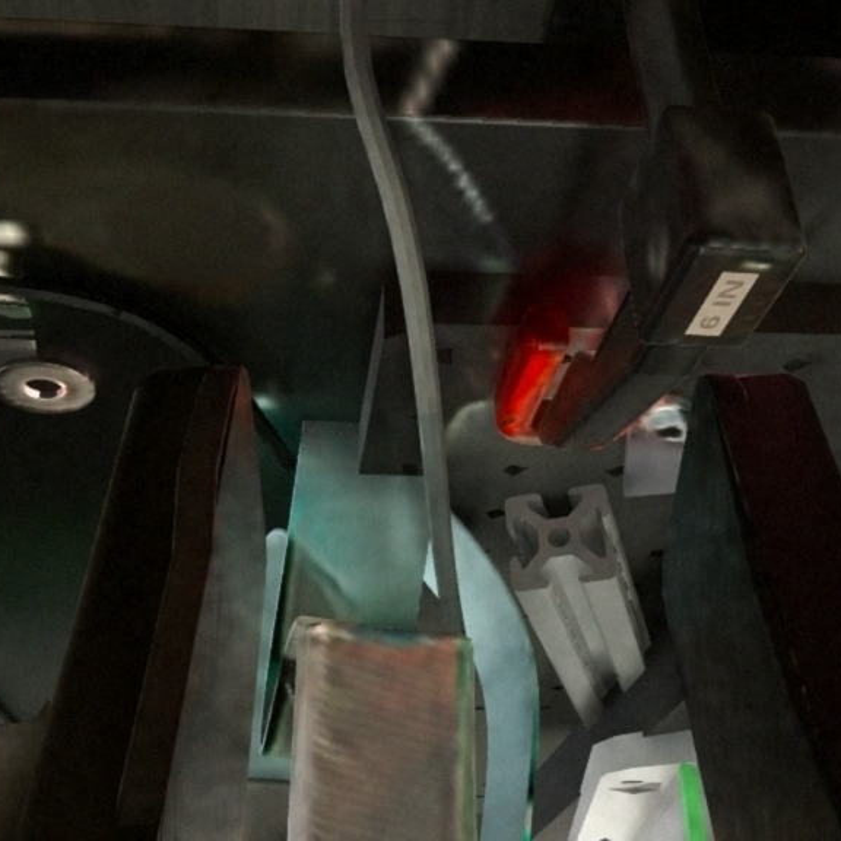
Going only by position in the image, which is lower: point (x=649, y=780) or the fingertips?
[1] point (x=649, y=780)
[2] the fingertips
1

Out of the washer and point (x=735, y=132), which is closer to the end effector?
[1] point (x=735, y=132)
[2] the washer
1

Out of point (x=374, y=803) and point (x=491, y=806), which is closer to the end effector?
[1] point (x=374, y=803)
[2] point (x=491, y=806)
1

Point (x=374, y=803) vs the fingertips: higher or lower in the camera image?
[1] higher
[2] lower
2

